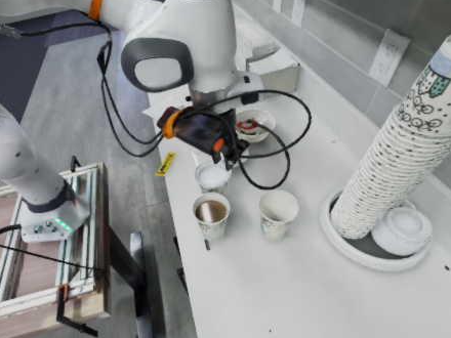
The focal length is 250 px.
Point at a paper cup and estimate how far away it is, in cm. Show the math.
Position in the image: (206, 204)
Edges: (203, 193), (224, 234)
Apparent size = sqrt((224 - 203)^2 + (234 - 193)^2) = 46 px
Real size ≈ 11.8 cm
Distance from the camera = focal length * real size / apparent size = 250 * 11.8 / 46 = 64.1 cm
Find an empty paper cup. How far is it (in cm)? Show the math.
Position in the image: (274, 223)
Edges: (261, 230), (288, 192)
Apparent size = sqrt((288 - 261)^2 + (230 - 192)^2) = 47 px
Real size ≈ 11.4 cm
Distance from the camera = focal length * real size / apparent size = 250 * 11.4 / 47 = 60.6 cm
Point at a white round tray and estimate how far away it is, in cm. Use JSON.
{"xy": [372, 257], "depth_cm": 54.9}
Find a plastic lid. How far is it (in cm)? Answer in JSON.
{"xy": [408, 229], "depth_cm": 53.9}
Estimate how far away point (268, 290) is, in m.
0.565
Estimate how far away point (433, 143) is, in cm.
37.2
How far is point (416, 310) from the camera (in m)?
0.506
